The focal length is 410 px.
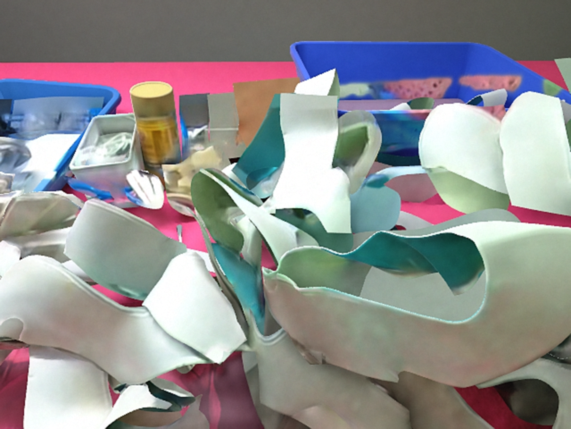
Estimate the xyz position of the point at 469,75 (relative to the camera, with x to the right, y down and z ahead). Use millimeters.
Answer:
(486, -366, 1085)

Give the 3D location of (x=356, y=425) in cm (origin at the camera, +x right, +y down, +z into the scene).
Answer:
(5.8, 17.4, 33.9)

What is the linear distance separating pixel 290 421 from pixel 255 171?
293mm

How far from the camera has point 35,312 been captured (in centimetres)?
38.7

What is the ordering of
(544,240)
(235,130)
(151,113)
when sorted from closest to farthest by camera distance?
(544,240) < (151,113) < (235,130)

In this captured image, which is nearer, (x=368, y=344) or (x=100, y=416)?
(x=368, y=344)

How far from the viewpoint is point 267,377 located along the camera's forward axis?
362 mm

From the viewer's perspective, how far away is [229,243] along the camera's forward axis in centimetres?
41.8

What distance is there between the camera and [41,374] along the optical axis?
375mm

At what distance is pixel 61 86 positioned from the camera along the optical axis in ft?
2.99

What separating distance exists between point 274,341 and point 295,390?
0.05 metres

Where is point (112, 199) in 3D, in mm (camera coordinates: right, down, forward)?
(-254, -22, 605)

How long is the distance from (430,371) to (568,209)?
19.8 cm

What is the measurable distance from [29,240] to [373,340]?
0.41 meters

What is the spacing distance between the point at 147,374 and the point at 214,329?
0.210 ft

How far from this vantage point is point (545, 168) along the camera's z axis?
387mm

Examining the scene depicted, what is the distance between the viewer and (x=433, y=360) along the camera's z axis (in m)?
0.30

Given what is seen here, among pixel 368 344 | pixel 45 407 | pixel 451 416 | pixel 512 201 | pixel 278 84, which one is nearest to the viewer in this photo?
pixel 368 344

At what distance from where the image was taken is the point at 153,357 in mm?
337

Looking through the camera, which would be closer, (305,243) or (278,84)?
(305,243)

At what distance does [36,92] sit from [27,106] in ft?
0.25

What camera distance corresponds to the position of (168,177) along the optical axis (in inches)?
24.71

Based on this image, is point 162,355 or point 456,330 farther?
point 162,355
